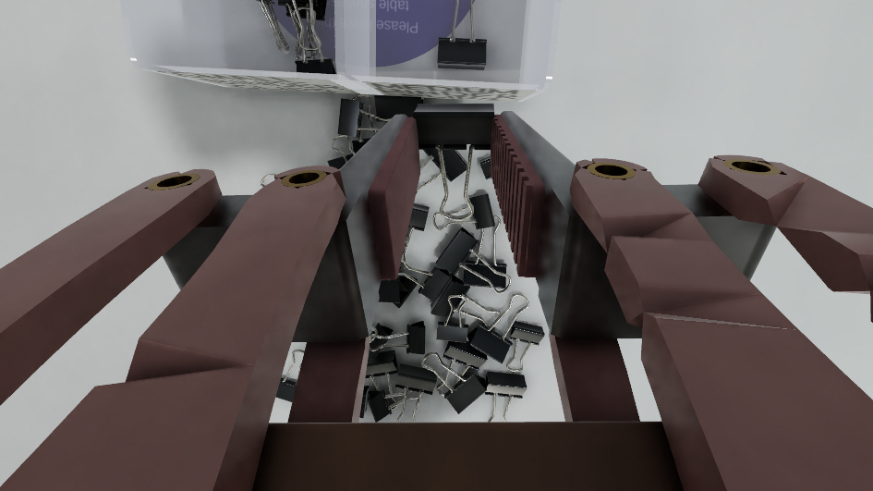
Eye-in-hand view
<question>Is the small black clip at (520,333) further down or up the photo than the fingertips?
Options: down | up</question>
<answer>down</answer>
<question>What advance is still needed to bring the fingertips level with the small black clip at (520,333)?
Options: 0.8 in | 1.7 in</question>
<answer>1.7 in</answer>
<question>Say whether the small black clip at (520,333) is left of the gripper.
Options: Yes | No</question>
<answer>No</answer>
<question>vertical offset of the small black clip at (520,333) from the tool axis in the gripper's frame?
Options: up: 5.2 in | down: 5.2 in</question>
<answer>down: 5.2 in</answer>
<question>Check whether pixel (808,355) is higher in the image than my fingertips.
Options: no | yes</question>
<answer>no</answer>
